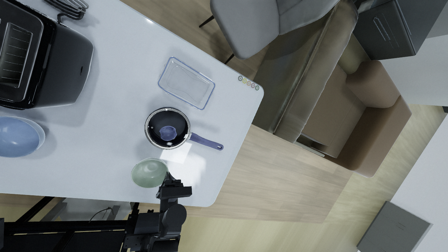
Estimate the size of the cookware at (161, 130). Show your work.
True size ≈ 16.4 cm
Opposite edges: (146, 136), (188, 121)
Apparent size = sqrt((188 - 146)^2 + (136 - 121)^2) = 45 px
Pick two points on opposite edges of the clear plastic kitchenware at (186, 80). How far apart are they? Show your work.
True size ≈ 13.4 cm
Opposite edges: (177, 99), (193, 68)
Apparent size = sqrt((193 - 177)^2 + (99 - 68)^2) = 35 px
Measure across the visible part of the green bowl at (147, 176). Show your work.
True size ≈ 13.5 cm
Opposite edges: (140, 186), (159, 158)
Apparent size = sqrt((159 - 140)^2 + (186 - 158)^2) = 34 px
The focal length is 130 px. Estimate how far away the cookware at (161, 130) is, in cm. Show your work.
Depth = focal length * true size / apparent size = 130 * 16.4 / 45 = 47.4 cm
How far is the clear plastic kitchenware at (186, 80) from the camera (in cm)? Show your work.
Depth = focal length * true size / apparent size = 130 * 13.4 / 35 = 49.8 cm
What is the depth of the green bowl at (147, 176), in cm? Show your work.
Depth = focal length * true size / apparent size = 130 * 13.5 / 34 = 51.6 cm
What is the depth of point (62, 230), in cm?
62.8
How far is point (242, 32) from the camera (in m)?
0.864
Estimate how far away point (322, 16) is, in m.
0.721
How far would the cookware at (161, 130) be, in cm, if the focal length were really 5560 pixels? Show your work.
Depth = focal length * true size / apparent size = 5560 * 16.4 / 45 = 2026.3 cm
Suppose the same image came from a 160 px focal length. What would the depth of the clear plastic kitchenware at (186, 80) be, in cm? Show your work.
Depth = focal length * true size / apparent size = 160 * 13.4 / 35 = 61.3 cm
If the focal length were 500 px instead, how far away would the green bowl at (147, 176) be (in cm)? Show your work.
Depth = focal length * true size / apparent size = 500 * 13.5 / 34 = 198.5 cm
